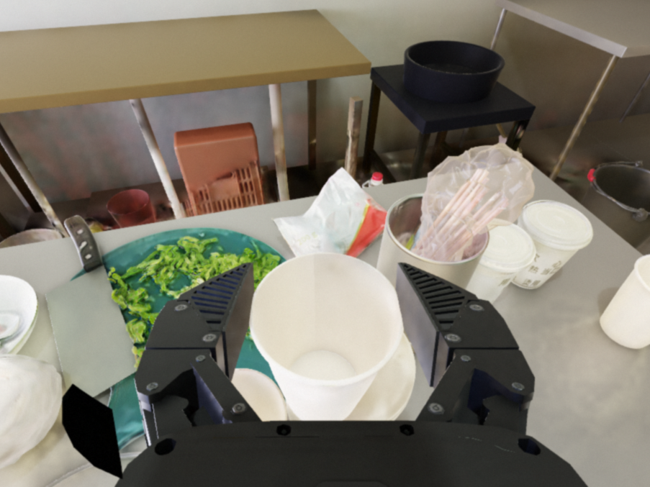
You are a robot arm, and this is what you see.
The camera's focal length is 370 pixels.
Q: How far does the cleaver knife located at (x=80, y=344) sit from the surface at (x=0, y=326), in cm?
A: 11.1 cm.
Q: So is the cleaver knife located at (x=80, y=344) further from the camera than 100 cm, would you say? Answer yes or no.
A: No.
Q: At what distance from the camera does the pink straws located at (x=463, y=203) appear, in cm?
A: 33.1 cm.
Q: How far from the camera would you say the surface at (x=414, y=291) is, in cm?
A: 16.6 cm.
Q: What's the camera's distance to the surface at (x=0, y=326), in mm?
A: 439 mm.
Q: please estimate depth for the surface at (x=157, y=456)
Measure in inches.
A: 2.6 in.
